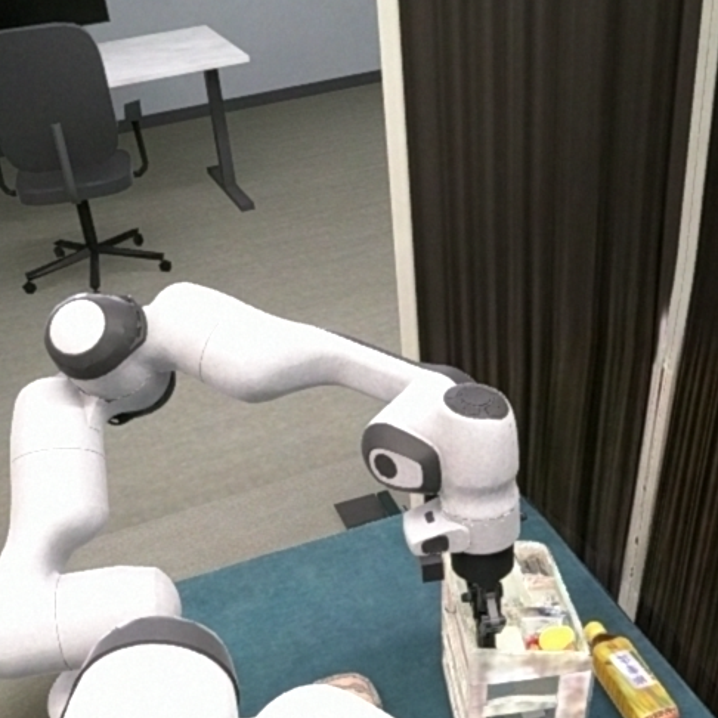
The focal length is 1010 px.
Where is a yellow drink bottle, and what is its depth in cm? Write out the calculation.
Location: (653, 712)
Edges: (611, 699), (651, 673)
Size in the image = √((651 − 611)² + (699 − 673)²) = 48 px
Actual size ≈ 6.7 cm
Distance from the camera = focal length × actual size ÷ size in the image = 1010 × 6.7 ÷ 48 = 141.0 cm
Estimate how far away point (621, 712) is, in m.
1.410
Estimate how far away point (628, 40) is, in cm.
153.8
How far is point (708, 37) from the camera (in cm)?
157.1
